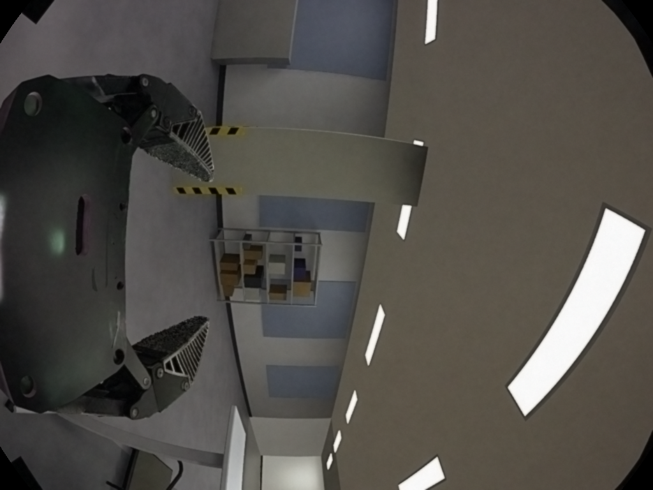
Query: How much distance separates the camera from the spot at pixel <99, 386> (m)? Return JSON.
Result: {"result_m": 0.071}
Query: The spot at pixel <114, 379> to the spot at pixel <139, 79>, how far (m)? Return JSON.
Result: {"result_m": 0.132}
Query: If I'm looking through this camera, how far away is the spot at pixel <149, 384> (m)? Return JSON.
Result: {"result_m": 0.086}
Query: Depth estimate for the spot at pixel <117, 378>, please. [m] Return JSON.
Result: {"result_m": 0.082}
Query: Give me the range from the camera to the spot at pixel <80, 270>. [m] Return JSON.
Result: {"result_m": 0.048}
